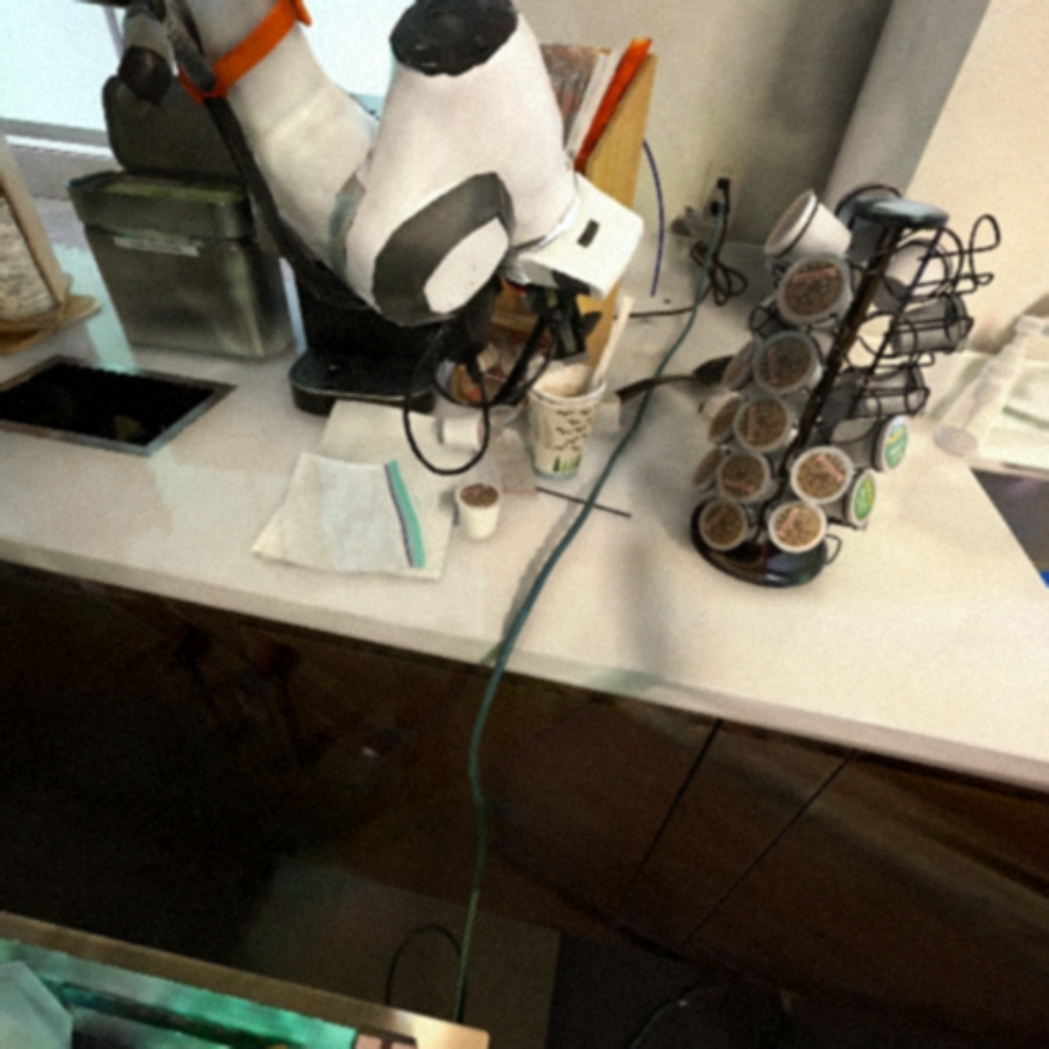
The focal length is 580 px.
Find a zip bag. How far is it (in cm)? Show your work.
Position in the image: (349, 509)
Edges: (285, 512), (413, 512)
Apparent size = 413 - 285 = 128 px
Real size ~ 12.8 cm
Distance = focal length * real size / apparent size = 580 * 12.8 / 128 = 58.0 cm
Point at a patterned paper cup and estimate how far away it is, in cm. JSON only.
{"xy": [562, 455], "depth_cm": 67.7}
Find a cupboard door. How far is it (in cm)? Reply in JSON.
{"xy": [904, 855], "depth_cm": 62.6}
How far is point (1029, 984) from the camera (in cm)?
76.5
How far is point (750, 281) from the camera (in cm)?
123.1
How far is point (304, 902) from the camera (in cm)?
110.7
